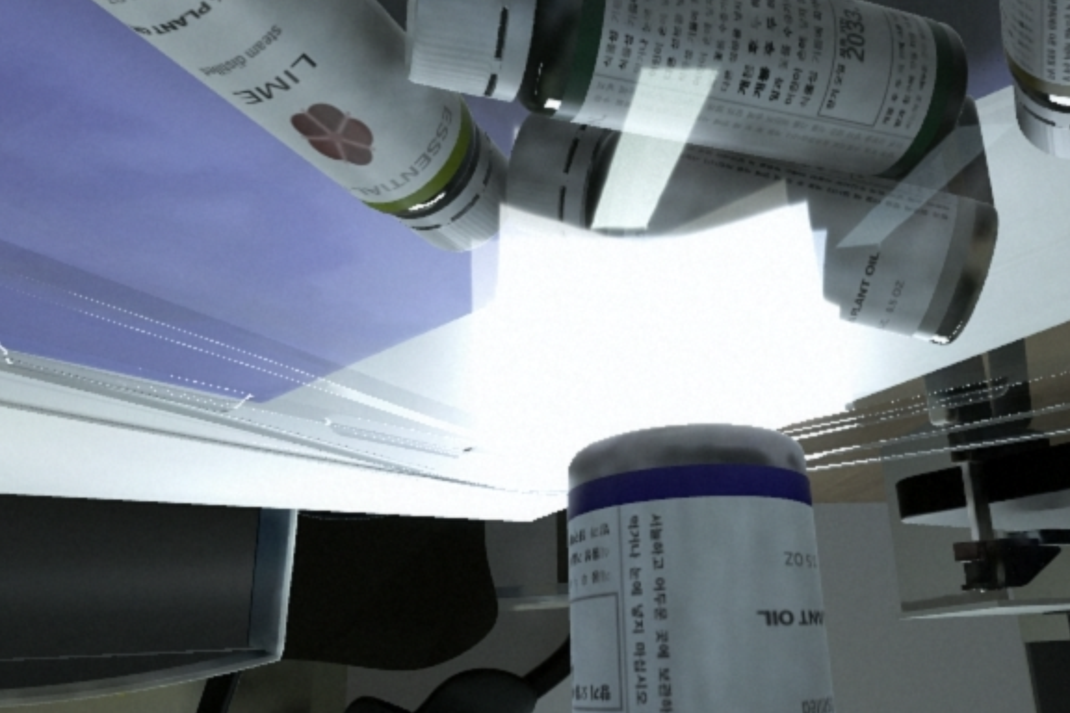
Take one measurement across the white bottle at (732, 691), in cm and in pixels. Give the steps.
Real span ≈ 2.2 cm
Edges: (572, 695), (831, 689)
Span in pixels = √((831 − 572)² + (695 − 689)²) = 259 px
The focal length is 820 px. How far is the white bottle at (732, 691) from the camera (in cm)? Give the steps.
Distance = focal length × real span / span in pixels = 820 × 2.2 / 259 = 7.0 cm
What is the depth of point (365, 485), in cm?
44.8
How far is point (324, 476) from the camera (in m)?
0.422
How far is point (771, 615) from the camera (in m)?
0.067
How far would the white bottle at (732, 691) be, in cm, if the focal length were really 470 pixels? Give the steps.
Distance = focal length × real span / span in pixels = 470 × 2.2 / 259 = 4.0 cm
